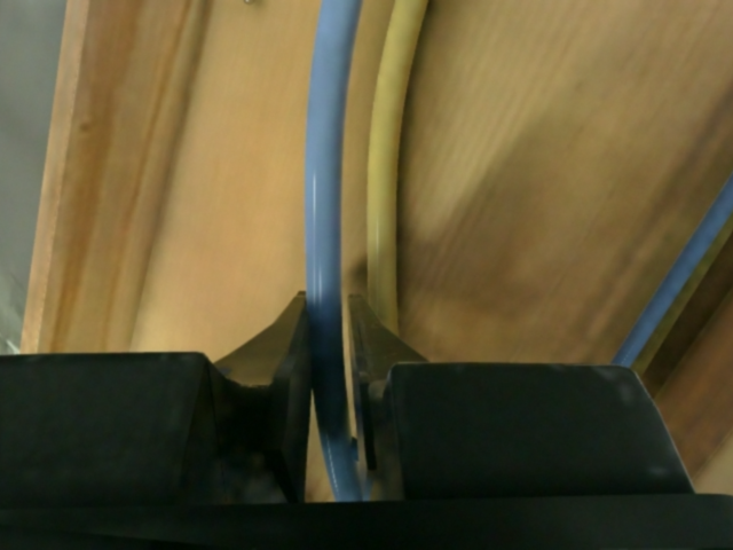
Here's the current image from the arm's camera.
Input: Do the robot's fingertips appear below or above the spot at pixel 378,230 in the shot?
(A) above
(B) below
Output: B
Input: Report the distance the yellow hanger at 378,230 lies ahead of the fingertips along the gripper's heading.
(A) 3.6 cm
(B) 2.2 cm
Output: B
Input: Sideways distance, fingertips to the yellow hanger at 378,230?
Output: right: 1.6 cm
